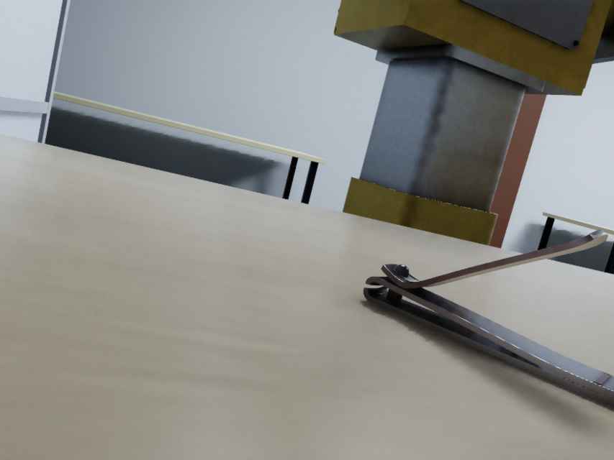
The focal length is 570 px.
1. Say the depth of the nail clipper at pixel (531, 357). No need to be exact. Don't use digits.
twelve centimetres
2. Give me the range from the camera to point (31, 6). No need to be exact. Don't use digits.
one hundred forty-one centimetres
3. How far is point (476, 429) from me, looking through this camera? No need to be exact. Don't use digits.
nine centimetres
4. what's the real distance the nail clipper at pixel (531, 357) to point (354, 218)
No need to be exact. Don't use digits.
twenty-three centimetres
